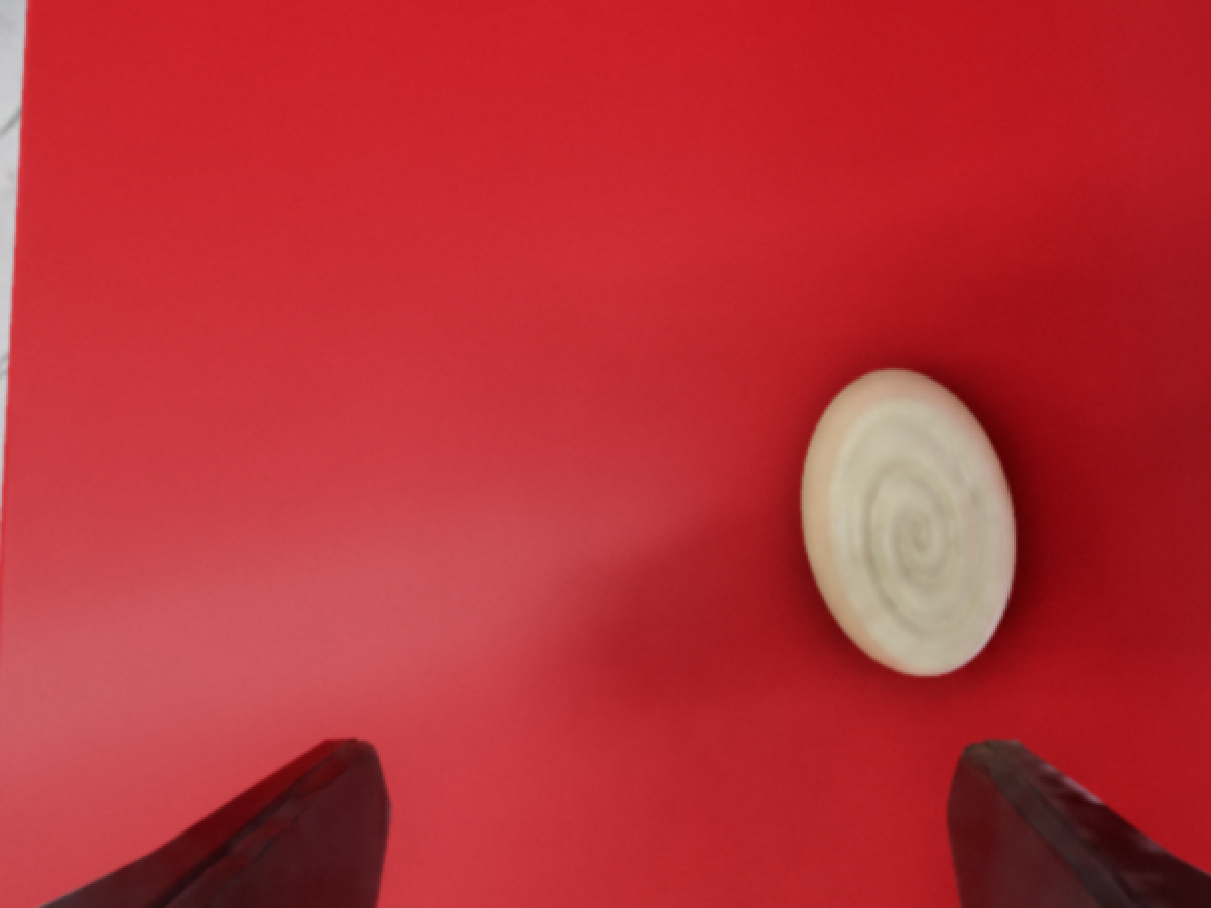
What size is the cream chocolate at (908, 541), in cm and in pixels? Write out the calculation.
Real span ~ 3.8 cm
Edges: (908, 370), (908, 674)
Span in pixels = 674 - 370 = 304 px
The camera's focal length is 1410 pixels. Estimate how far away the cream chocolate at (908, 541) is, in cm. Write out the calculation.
Distance from the camera = focal length * real span / span in pixels = 1410 * 3.8 / 304 = 17.6 cm
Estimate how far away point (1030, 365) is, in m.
0.180
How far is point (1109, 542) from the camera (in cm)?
18.3
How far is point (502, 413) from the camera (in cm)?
18.6
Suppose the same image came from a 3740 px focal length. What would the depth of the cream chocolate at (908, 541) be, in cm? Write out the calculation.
Distance from the camera = focal length * real span / span in pixels = 3740 * 3.8 / 304 = 46.8 cm
